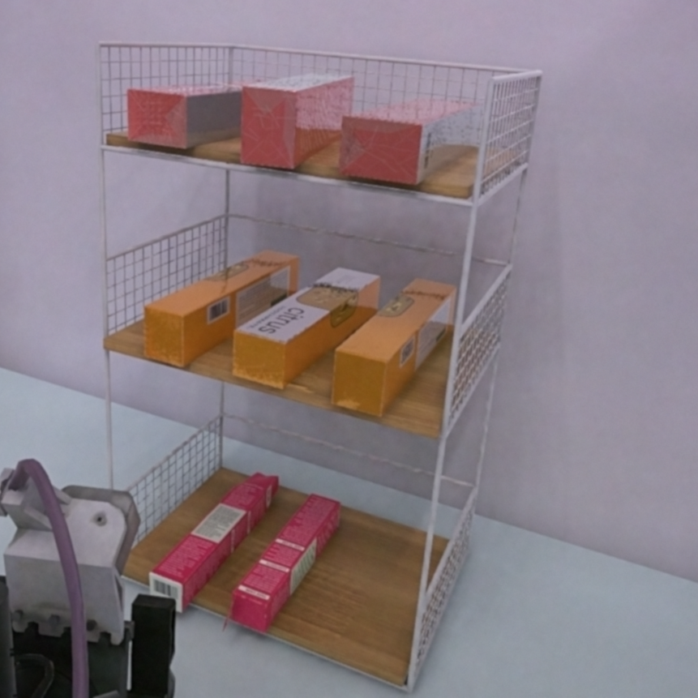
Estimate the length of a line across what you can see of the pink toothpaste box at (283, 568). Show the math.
True size ≈ 4.5 cm
Opposite edges: (263, 554), (301, 580)
Size in the image = √((301 − 263)² + (580 − 554)²) = 46 px
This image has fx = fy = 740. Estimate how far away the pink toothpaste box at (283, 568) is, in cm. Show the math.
Distance from the camera = focal length × true size ÷ size in the image = 740 × 4.5 ÷ 46 = 72.4 cm
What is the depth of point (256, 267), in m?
0.689
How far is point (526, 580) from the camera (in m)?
0.741
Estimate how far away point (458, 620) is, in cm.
68.4
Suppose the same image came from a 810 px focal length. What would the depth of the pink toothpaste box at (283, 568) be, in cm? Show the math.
Distance from the camera = focal length × true size ÷ size in the image = 810 × 4.5 ÷ 46 = 79.2 cm
